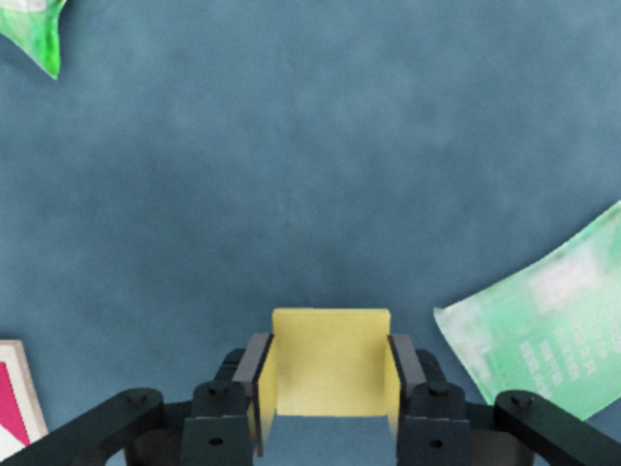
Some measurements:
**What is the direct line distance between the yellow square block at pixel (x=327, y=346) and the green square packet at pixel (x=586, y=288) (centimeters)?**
11.4

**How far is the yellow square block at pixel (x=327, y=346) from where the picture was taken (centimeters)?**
15.3

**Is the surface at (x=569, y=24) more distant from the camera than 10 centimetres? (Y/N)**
Y.

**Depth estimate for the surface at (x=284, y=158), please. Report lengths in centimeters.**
19.2

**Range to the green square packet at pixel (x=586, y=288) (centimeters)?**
18.9

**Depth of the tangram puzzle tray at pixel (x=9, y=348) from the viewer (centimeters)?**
20.5

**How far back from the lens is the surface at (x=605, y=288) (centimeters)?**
18.9

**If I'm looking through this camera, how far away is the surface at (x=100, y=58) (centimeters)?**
18.9

